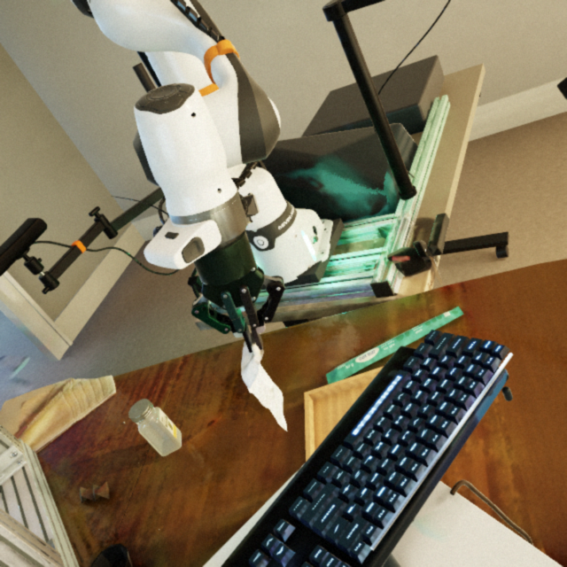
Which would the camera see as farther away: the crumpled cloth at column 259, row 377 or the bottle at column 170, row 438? the bottle
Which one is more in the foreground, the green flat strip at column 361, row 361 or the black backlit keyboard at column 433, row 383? the black backlit keyboard
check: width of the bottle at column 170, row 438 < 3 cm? no
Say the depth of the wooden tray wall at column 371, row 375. roughly 89.5 cm
